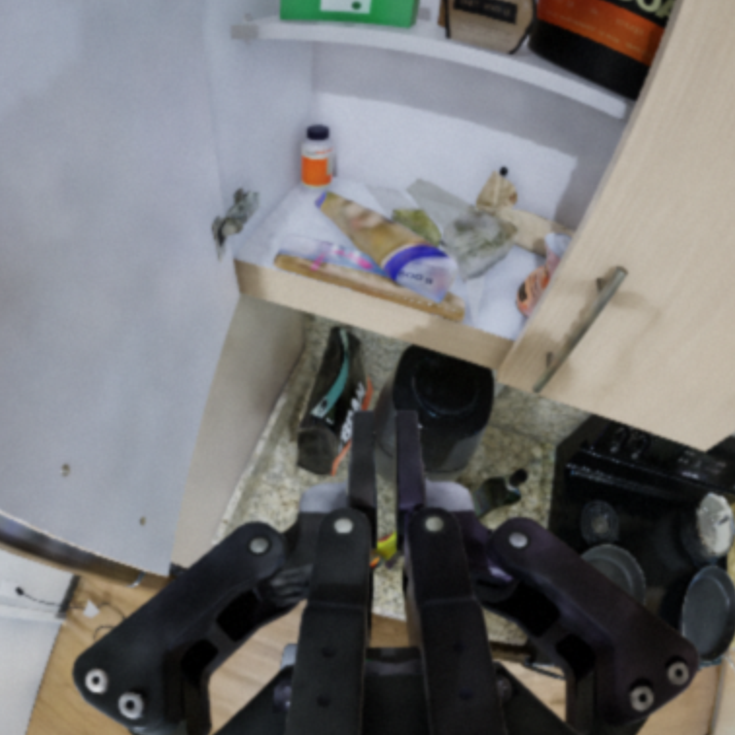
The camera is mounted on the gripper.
[request] Compare the surface at column 282, row 403 with the surface at column 109, row 310: which one is closer to the camera? Use a full sentence.
[reply] Between the surface at column 109, row 310 and the surface at column 282, row 403, the nearer to the camera turns out to be the surface at column 109, row 310.
[request] Depth estimate for the frying pan at column 704, row 613, please. Answer in millimetres. Use a full sentence.
[reply] In this image, the depth of the frying pan at column 704, row 613 is roughly 745 mm.
[request] How far is it from the frying pan at column 704, row 613 over to the surface at column 551, row 524 in millimetres? Use a full sentence.
[reply] The 3D distance between the frying pan at column 704, row 613 and the surface at column 551, row 524 comes to 659 mm.
[request] camera to the surface at column 195, row 187 distance pls
Answer in millimetres. Use a full sentence.
[reply] From where the picture was taken, the surface at column 195, row 187 is about 356 mm away.
[request] Tell me how far into the scene the surface at column 551, row 524 sits, measured from the camera. Answer in millimetres. Use a full sentence.
[reply] From the viewpoint of this photo, the surface at column 551, row 524 is 973 mm away.
[request] How far is the surface at column 545, row 455 from where the picture was taken in millimetres? Use a full sentence.
[reply] From the viewpoint of this photo, the surface at column 545, row 455 is 1113 mm away.
